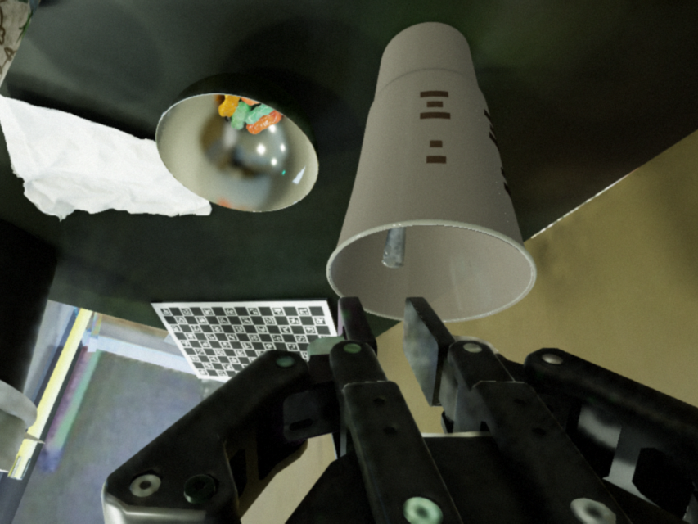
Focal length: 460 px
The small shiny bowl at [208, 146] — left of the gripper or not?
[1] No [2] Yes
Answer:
2
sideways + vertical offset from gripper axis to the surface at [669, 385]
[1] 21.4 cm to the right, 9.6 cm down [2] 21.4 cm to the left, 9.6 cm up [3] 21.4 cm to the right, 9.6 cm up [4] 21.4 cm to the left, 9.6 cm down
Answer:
1
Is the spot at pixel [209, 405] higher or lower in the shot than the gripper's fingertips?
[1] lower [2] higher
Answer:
1
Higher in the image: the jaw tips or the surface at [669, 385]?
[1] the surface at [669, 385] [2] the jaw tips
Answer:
2
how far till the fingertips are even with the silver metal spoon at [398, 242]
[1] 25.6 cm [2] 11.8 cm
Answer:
2
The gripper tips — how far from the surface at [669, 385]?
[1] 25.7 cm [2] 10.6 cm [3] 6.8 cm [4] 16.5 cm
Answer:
1
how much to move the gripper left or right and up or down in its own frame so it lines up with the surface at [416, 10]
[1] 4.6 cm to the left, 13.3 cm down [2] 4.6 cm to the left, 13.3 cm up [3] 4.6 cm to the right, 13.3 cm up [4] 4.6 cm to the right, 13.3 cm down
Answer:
3
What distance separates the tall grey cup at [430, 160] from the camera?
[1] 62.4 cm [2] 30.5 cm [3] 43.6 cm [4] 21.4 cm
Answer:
4
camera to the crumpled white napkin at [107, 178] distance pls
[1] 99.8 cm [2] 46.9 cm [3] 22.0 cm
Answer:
2
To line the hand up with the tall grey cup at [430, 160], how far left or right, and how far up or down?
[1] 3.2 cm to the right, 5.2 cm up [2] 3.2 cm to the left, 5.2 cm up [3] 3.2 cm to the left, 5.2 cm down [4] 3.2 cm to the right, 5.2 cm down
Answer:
1
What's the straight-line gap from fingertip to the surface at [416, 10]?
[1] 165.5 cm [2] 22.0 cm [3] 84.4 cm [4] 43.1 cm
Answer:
2
